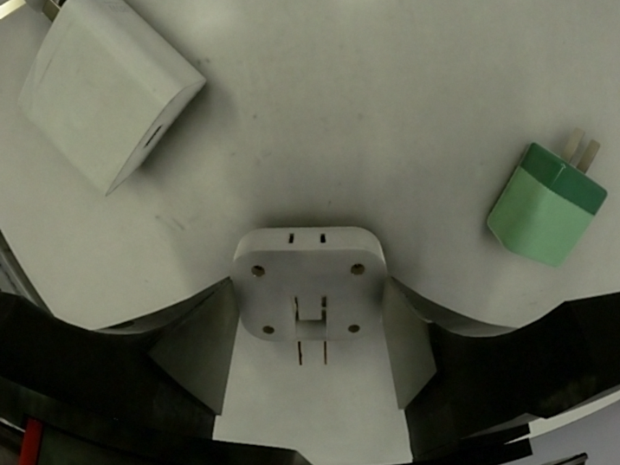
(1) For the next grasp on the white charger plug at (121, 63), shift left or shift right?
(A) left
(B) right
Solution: (A) left
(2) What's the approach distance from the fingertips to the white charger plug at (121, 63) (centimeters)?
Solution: 0.9 cm.
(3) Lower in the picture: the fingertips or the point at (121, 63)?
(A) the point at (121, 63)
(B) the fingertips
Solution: (B) the fingertips
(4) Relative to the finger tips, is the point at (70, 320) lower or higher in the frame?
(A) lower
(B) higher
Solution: (A) lower
